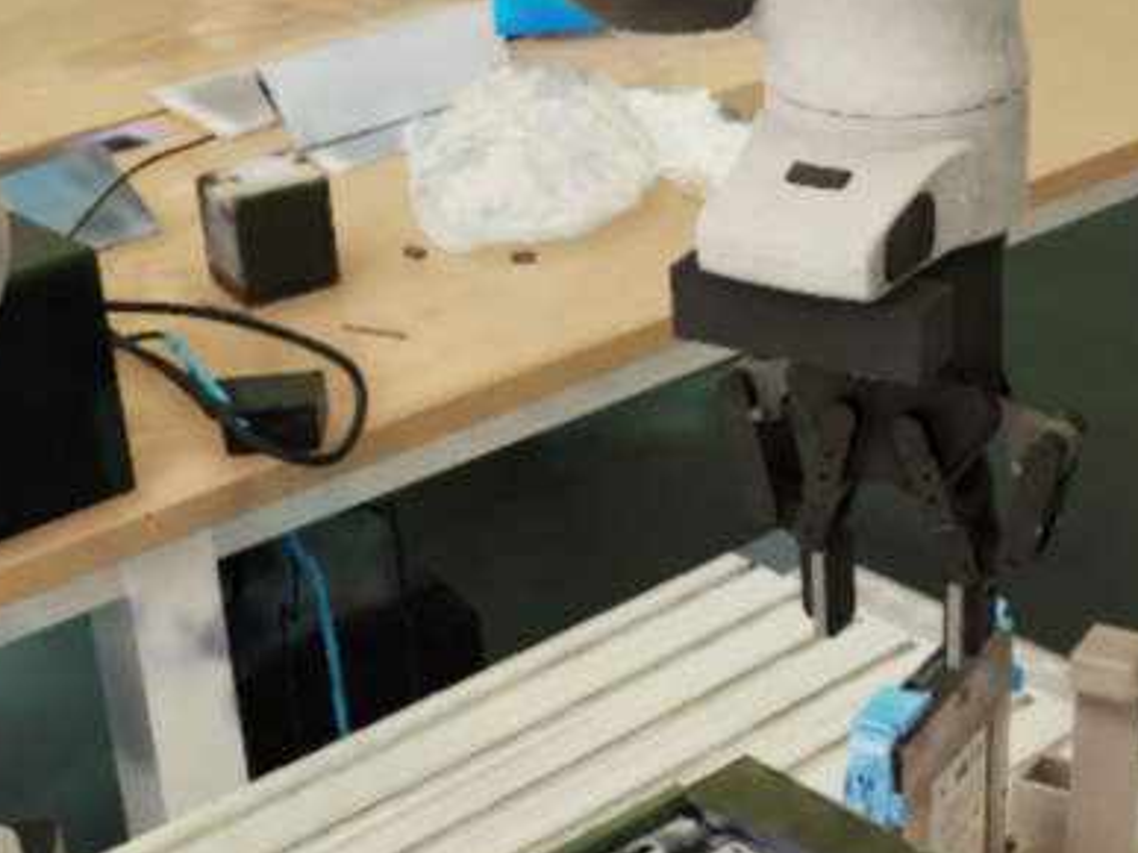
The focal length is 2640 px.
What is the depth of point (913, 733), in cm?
99.9
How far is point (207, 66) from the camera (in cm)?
233.8
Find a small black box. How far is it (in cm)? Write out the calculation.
Location: (289, 201)
Opposite edges: (258, 159), (280, 302)
Apparent size = sqrt((280 - 258)**2 + (302 - 159)**2) = 145 px
Actual size ~ 10.3 cm
Depth = focal length * actual size / apparent size = 2640 * 10.3 / 145 = 187.5 cm
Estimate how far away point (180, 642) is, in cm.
168.2
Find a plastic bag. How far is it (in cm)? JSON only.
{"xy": [513, 175], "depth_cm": 190.5}
